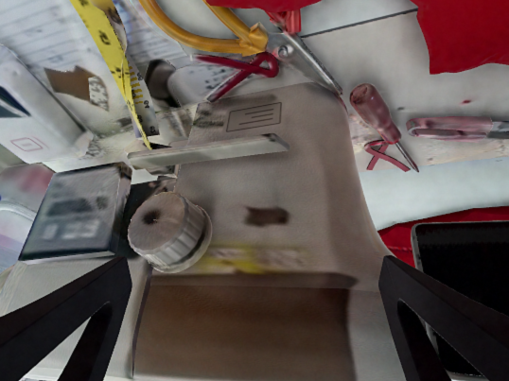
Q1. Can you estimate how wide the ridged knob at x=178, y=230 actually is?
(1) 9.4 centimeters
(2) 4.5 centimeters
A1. (2)

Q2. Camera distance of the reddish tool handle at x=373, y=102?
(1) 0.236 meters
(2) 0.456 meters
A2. (1)

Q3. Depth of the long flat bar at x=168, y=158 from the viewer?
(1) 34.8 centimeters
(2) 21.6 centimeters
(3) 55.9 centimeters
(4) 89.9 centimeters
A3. (2)

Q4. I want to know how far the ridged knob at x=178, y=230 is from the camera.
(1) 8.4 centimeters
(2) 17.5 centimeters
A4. (2)

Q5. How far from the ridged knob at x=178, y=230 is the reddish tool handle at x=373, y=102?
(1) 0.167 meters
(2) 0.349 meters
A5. (1)

